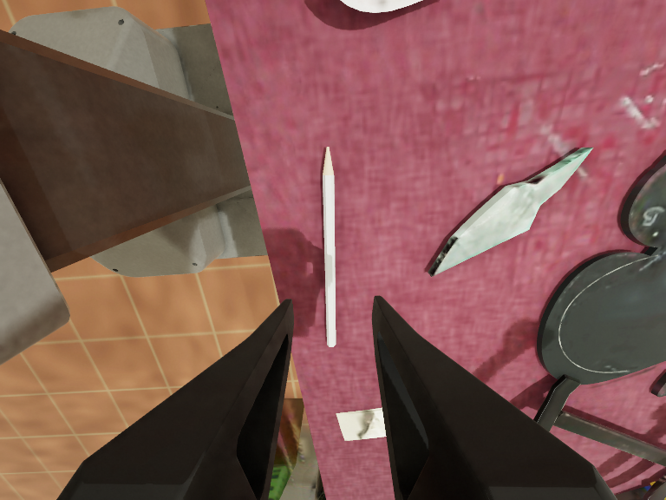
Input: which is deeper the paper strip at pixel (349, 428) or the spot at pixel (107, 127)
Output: The paper strip at pixel (349, 428)
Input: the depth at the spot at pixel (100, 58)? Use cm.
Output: 38.4 centimetres
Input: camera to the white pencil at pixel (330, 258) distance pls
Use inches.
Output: 5.9 inches
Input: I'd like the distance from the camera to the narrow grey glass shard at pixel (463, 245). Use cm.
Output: 14.4 centimetres
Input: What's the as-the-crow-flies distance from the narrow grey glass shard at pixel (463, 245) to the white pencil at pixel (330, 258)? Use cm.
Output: 7.7 centimetres
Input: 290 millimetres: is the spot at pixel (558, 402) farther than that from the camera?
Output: No
